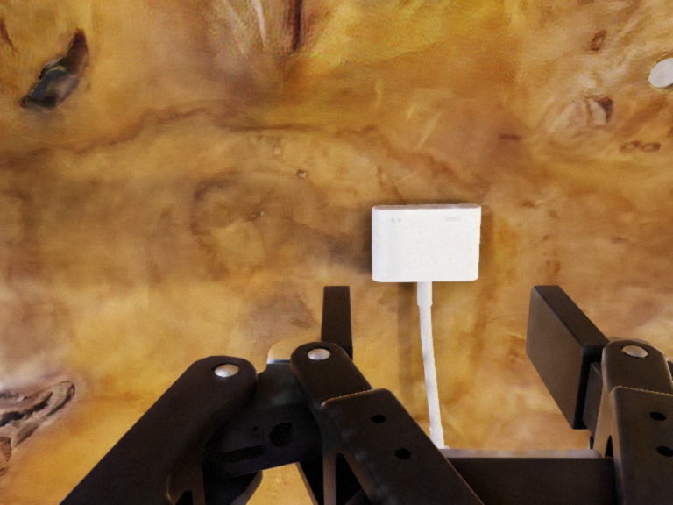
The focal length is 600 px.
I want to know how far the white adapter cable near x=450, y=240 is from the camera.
206 millimeters.
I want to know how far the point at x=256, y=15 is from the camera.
158 millimeters.
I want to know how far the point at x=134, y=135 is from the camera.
183 millimeters.
